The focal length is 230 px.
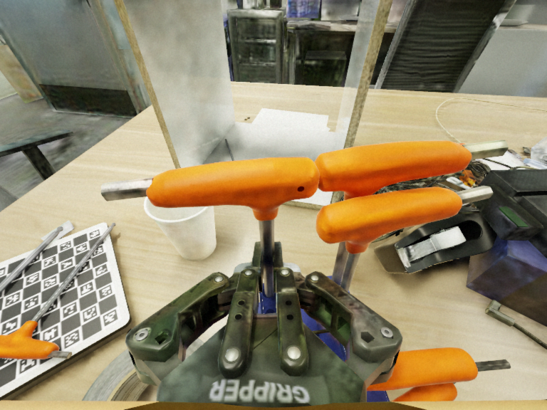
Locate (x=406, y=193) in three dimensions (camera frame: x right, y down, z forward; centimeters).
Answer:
(7.9, -0.7, 13.6)

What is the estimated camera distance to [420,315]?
0.30 m

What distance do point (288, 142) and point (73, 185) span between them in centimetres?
49.1

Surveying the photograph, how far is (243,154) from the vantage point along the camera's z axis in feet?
1.78

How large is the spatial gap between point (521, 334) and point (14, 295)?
2.132ft

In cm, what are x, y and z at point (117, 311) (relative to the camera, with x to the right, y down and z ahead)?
(-19.4, 13.3, 28.5)

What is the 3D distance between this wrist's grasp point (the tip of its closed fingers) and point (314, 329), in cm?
15.8

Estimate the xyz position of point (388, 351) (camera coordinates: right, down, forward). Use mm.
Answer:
(51, 66, 102)

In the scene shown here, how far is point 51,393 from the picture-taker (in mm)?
243

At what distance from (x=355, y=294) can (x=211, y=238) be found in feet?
0.73

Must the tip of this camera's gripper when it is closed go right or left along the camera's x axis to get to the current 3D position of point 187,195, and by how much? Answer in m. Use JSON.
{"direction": "left", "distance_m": 0.038}

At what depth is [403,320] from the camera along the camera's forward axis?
295 millimetres

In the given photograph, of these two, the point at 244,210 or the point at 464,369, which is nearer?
the point at 464,369

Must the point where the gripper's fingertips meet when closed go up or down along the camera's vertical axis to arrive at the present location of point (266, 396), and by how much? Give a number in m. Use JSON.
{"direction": "down", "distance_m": 0.032}

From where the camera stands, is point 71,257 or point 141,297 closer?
point 141,297

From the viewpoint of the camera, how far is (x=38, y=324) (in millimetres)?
275

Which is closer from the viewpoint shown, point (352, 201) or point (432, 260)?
point (352, 201)

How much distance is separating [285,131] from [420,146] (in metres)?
0.53

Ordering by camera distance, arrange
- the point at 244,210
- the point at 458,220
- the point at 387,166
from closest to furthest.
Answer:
the point at 387,166, the point at 458,220, the point at 244,210

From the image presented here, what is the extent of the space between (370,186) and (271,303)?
0.510 ft

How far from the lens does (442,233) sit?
12.30 inches

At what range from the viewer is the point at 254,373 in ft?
0.31

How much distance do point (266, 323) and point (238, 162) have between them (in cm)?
8.4

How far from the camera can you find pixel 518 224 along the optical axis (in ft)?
0.88

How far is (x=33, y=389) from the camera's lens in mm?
245

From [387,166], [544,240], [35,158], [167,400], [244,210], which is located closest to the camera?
[167,400]

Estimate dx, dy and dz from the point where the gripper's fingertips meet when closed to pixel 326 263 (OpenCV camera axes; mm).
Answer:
(86, 52, 159)
